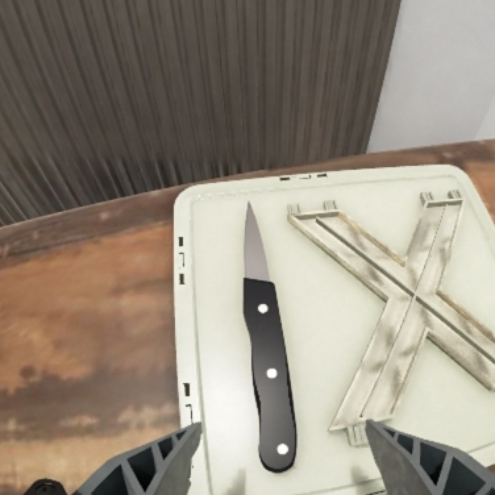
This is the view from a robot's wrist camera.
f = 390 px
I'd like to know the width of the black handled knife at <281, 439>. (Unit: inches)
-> 0.8 inches
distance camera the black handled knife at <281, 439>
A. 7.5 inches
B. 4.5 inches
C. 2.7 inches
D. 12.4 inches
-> A. 7.5 inches
